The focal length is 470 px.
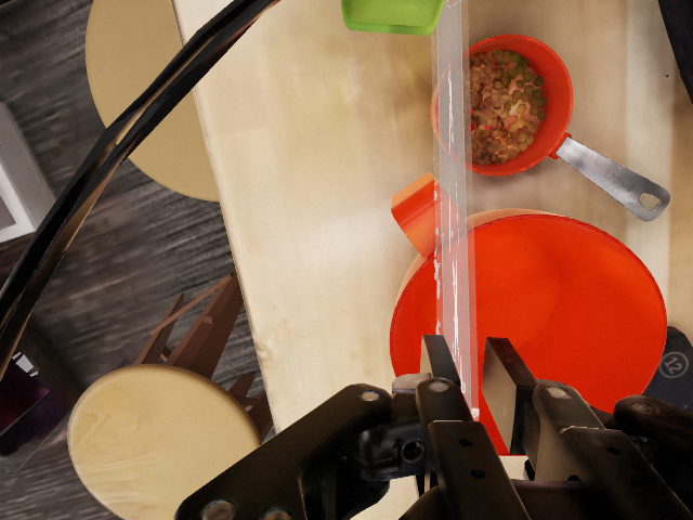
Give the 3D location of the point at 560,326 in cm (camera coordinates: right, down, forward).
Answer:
(14.4, 4.5, 31.3)

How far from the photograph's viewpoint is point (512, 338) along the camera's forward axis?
0.327 metres

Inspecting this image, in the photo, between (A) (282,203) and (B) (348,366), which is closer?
(A) (282,203)

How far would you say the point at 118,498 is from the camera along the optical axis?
81.5cm

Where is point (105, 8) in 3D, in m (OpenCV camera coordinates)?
(-0.300, -0.314, 0.580)

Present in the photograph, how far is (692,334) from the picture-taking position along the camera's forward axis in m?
0.321

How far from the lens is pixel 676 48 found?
23.8 centimetres

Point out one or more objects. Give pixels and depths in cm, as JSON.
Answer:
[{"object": "red measuring cup", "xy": [557, 112], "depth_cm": 26.4}, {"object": "long clear plastic strip", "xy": [447, 43], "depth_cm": 22.3}]

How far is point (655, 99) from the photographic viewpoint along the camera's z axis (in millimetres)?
279

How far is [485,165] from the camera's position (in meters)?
0.291

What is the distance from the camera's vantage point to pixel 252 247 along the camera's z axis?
12.72 inches

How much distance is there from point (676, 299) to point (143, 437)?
0.769 m

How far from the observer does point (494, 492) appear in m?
0.077

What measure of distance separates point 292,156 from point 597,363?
0.745 ft

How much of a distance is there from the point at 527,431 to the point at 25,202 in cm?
142.7

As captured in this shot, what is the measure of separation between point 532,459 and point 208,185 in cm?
58.8

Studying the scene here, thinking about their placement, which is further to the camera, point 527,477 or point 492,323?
point 492,323

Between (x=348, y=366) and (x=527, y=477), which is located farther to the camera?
(x=348, y=366)
